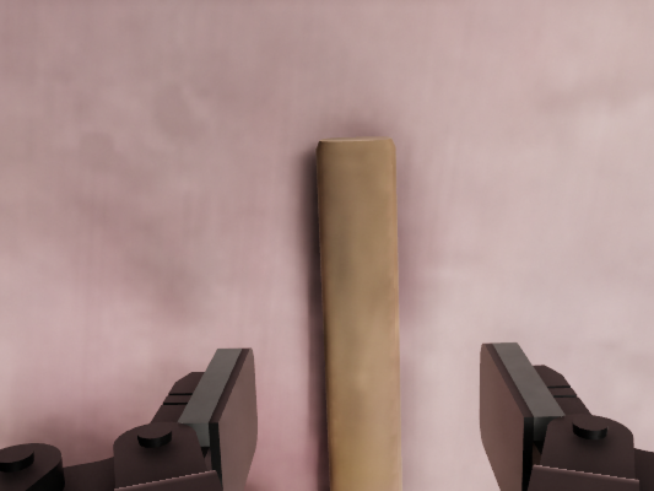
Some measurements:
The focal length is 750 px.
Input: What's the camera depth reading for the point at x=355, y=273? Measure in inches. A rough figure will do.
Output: Around 7 inches.
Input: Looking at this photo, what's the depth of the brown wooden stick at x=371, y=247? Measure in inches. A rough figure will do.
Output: Around 6 inches.
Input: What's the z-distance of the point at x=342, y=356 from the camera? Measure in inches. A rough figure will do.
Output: Around 7 inches.
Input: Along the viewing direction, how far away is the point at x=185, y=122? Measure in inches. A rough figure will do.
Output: Around 7 inches.
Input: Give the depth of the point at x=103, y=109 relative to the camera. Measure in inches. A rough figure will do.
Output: Around 7 inches.
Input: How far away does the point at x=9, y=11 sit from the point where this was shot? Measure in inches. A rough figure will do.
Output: Around 7 inches.
